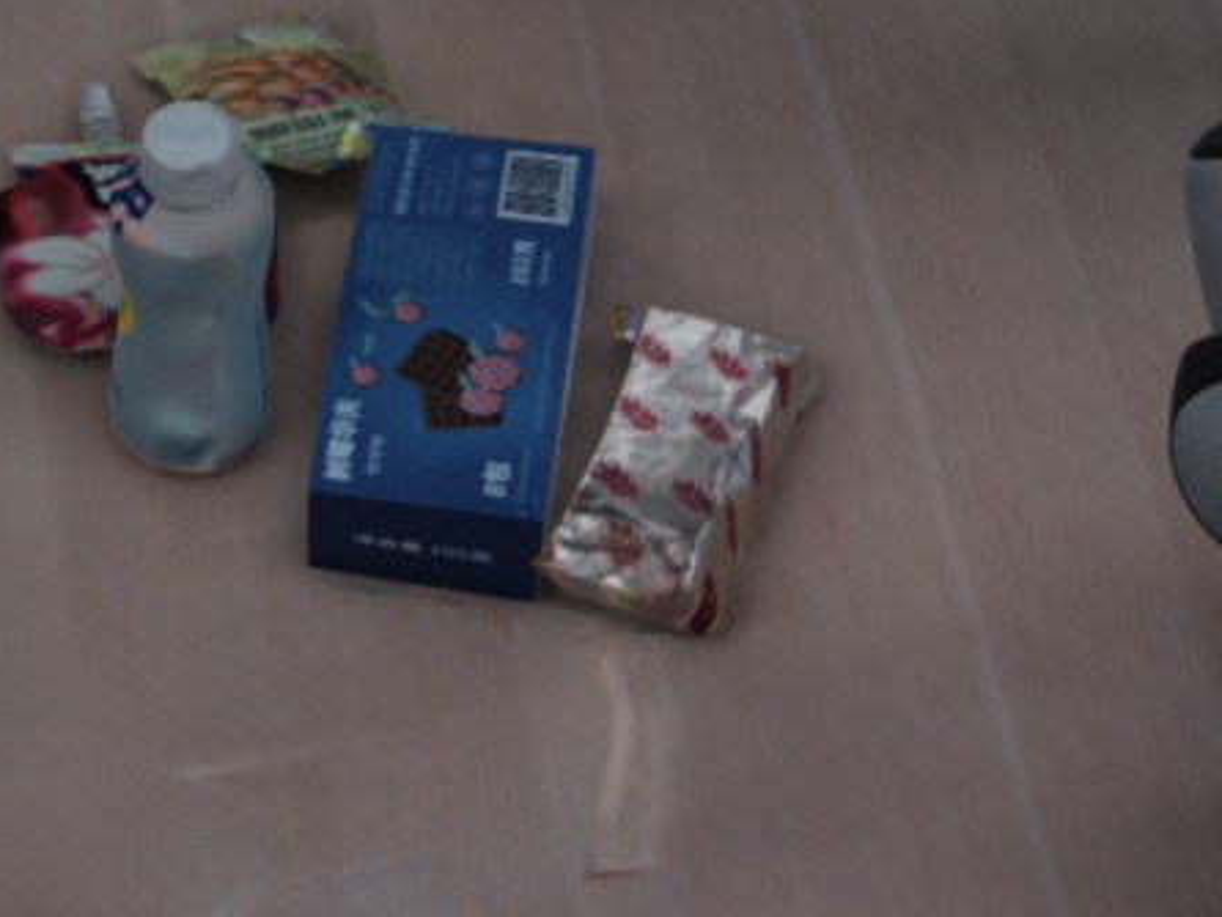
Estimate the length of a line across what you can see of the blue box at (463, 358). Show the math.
True size ≈ 10.1 cm
Endpoints: (332, 338), (571, 376)
Apparent size = √((571 − 332)² + (376 − 338)²) = 242 px
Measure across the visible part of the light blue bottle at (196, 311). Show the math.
True size ≈ 6.1 cm
Endpoints: (118, 311), (266, 311)
Apparent size = 266 − 118 = 148 px
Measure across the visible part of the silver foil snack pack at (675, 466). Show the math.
True size ≈ 7.6 cm
Endpoints: (601, 439), (766, 500)
Apparent size = √((766 − 601)² + (500 − 439)²) = 176 px
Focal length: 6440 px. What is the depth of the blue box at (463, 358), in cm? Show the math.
Depth = focal length × true size ÷ apparent size = 6440 × 10.1 ÷ 242 = 268.8 cm
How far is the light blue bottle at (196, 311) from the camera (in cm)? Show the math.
Depth = focal length × true size ÷ apparent size = 6440 × 6.1 ÷ 148 = 265.4 cm
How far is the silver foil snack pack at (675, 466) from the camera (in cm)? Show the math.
Depth = focal length × true size ÷ apparent size = 6440 × 7.6 ÷ 176 = 278.1 cm
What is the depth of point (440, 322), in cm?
268.9
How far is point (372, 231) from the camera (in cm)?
272.5
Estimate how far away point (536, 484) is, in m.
2.63
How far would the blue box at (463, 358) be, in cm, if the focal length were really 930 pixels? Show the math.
Depth = focal length × true size ÷ apparent size = 930 × 10.1 ÷ 242 = 38.8 cm
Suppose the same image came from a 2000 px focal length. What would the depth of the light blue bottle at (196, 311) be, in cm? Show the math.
Depth = focal length × true size ÷ apparent size = 2000 × 6.1 ÷ 148 = 82.4 cm
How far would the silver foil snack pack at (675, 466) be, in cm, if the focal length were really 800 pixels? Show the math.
Depth = focal length × true size ÷ apparent size = 800 × 7.6 ÷ 176 = 34.5 cm
